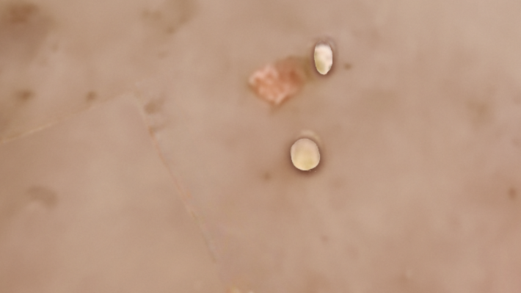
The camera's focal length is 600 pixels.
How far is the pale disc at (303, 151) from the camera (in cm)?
77.4
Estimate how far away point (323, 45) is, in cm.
78.5
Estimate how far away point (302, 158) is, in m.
0.712
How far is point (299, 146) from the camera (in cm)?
72.1
